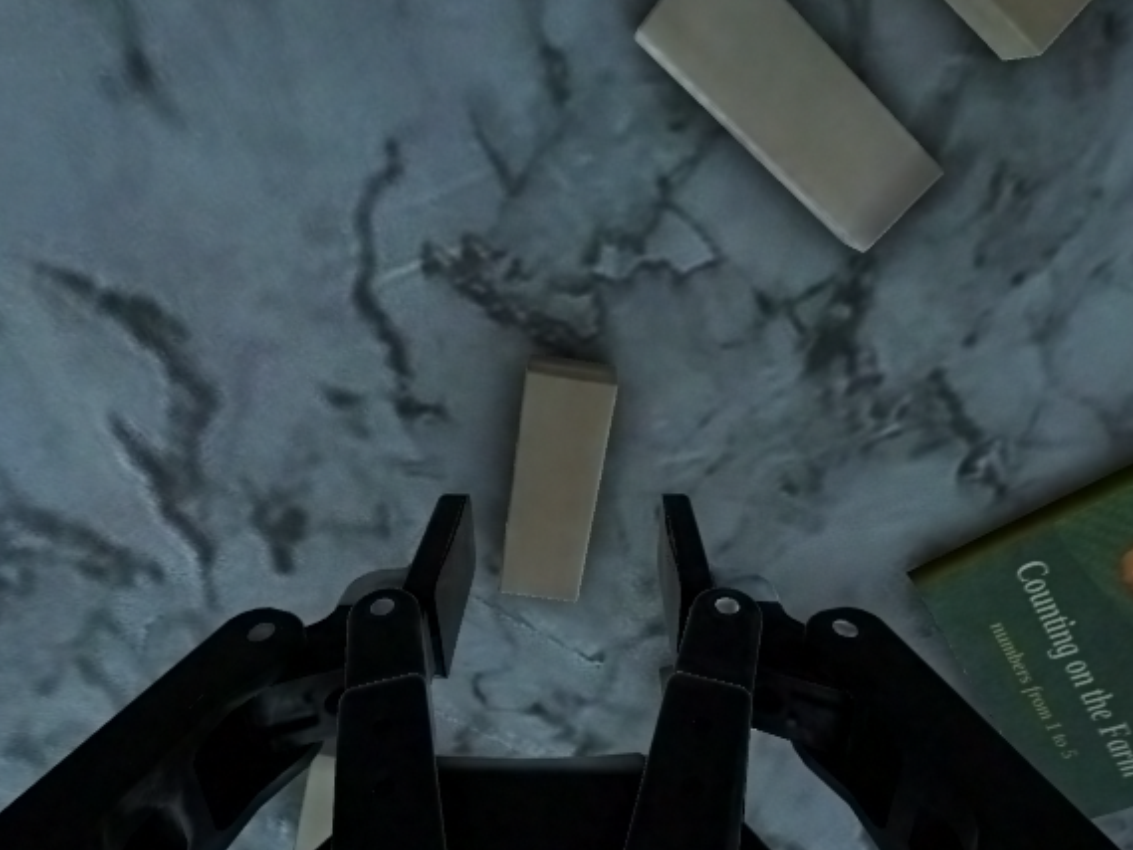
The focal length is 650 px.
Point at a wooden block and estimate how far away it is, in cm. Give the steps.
Position in the image: (556, 462)
Opposite edges: (514, 472), (598, 483)
Size in pixels = sqrt((598 - 514)^2 + (483 - 472)^2) = 85 px
Actual size: about 2.5 cm
Depth = focal length * actual size / size in pixels = 650 * 2.5 / 85 = 19.1 cm
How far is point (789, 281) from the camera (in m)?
0.18
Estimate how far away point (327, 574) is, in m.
0.22
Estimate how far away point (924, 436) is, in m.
0.20
